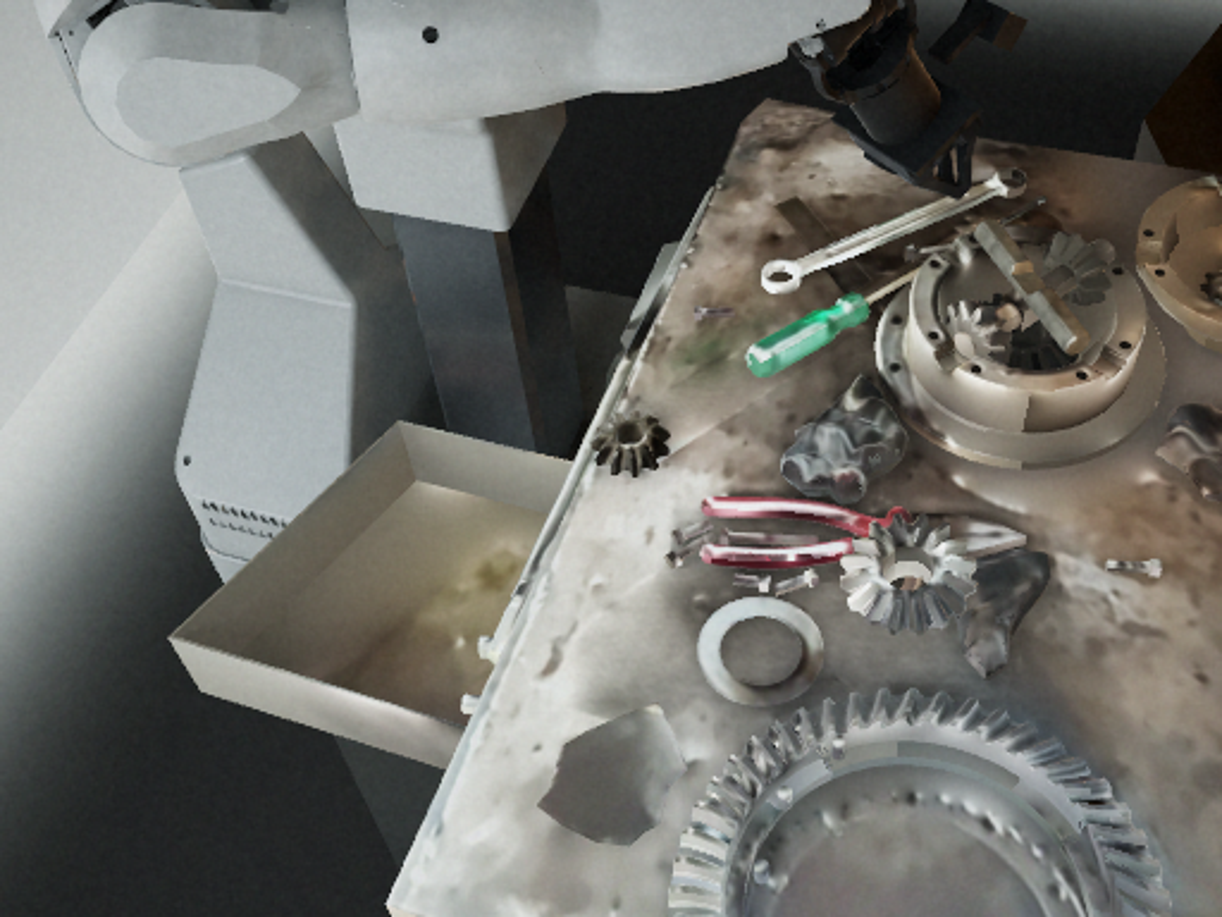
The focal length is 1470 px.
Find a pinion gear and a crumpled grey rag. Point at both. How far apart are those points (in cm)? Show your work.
Pinion gear: pixel (614, 452), depth ≈ 109.2 cm
Crumpled grey rag: pixel (838, 469), depth ≈ 105.9 cm
Offset across the image ≈ 16.2 cm
Depth offset = 109.2 - 105.9 = 3.3 cm
Distance = sqrt(offset across the image^2 + depth offset^2) = sqrt(16.2^2 + 3.3^2) = 16.5 cm
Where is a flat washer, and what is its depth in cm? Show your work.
Location: (707, 634)
Opposite edges: (696, 651), (823, 651)
Apparent size = 823 - 696 = 127 px
Actual size ≈ 8.5 cm
Distance from the camera = focal length * actual size / apparent size = 1470 * 8.5 / 127 = 98.4 cm
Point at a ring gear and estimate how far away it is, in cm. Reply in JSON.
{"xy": [1037, 777], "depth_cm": 89.7}
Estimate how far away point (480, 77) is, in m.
0.927
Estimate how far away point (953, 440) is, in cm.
106.7
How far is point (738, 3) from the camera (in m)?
0.932
